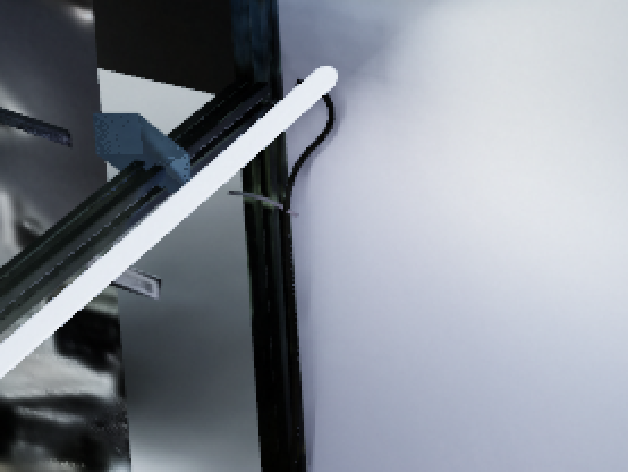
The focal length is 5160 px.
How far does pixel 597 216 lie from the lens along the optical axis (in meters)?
4.252

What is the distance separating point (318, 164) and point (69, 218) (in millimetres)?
322

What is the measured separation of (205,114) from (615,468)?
462 millimetres

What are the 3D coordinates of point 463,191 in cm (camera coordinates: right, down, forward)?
(12.5, -3.7, 431.4)

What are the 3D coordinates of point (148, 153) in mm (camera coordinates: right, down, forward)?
(-135, -68, 4210)

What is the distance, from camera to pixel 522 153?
426.3 cm

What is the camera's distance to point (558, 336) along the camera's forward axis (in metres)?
4.330

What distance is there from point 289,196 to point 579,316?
0.885 feet

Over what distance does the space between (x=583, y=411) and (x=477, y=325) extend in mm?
116

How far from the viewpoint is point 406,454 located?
447.8 cm

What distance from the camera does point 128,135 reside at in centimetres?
421.2

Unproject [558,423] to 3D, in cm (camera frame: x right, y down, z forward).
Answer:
(20.7, 15.8, 437.2)

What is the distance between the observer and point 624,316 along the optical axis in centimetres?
428.3

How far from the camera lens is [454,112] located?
4.282 metres

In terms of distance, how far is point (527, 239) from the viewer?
4301 millimetres

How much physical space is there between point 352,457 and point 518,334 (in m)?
0.239

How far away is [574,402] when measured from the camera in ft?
14.281

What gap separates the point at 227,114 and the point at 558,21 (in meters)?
0.297
